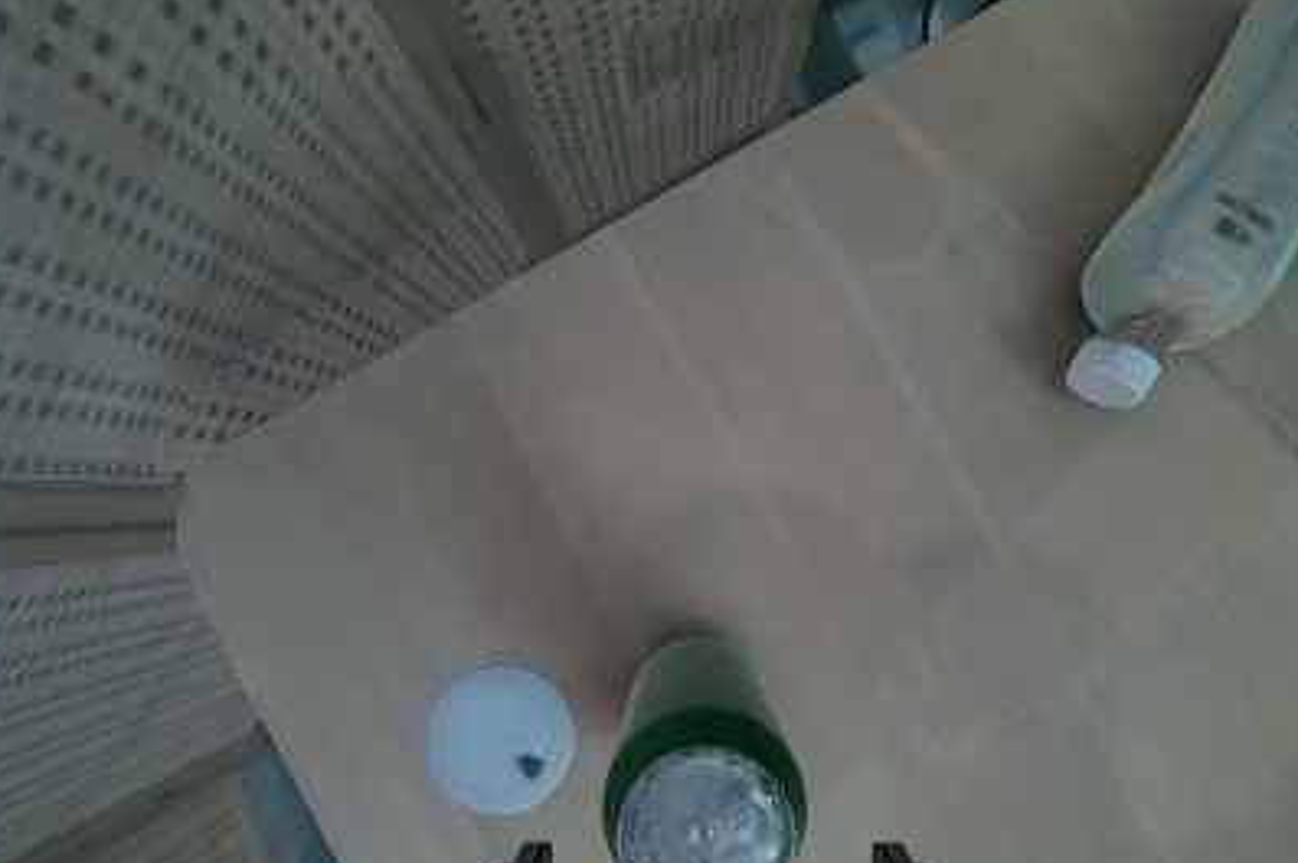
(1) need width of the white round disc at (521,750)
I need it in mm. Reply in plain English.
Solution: In reality, the white round disc at (521,750) is 70 millimetres wide.
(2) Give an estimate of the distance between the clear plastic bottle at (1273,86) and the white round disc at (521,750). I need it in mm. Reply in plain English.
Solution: The segment joining the clear plastic bottle at (1273,86) and the white round disc at (521,750) has a length of 429 millimetres.
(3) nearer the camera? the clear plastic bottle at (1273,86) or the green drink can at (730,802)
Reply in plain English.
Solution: Comparing the clear plastic bottle at (1273,86) and the green drink can at (730,802), the smaller distance from the camera belongs to the green drink can.
